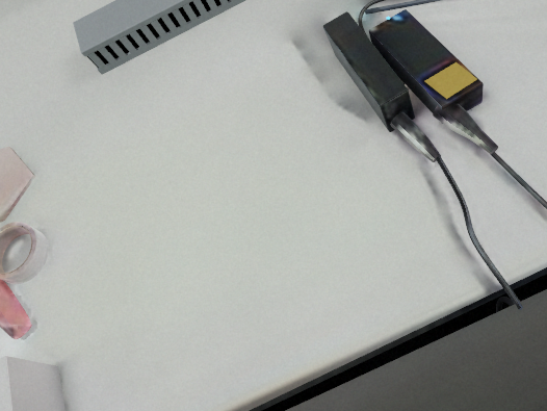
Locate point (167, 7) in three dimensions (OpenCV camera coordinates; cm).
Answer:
(-10.9, -20.8, 56.2)

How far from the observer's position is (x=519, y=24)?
1.566ft

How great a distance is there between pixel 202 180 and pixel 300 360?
0.192 meters

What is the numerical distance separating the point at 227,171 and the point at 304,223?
96 mm

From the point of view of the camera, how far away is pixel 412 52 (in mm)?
464

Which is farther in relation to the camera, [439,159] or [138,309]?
[138,309]

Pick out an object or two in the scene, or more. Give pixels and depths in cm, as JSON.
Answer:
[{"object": "adapter", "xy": [370, 75], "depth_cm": 45.0}]

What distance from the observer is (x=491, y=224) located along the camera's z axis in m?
0.418

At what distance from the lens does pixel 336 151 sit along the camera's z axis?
1.588 ft

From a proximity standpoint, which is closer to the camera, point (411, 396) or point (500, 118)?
point (411, 396)

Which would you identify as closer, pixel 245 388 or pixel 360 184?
pixel 245 388

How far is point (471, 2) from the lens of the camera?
502 mm

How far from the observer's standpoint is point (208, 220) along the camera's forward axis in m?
0.496

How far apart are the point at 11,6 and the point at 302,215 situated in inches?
19.89

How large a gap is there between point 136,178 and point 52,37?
24.9 cm

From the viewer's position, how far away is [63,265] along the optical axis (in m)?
0.524

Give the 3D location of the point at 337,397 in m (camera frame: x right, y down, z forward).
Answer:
(0.047, 0.138, 0.392)

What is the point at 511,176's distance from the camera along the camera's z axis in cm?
42.7
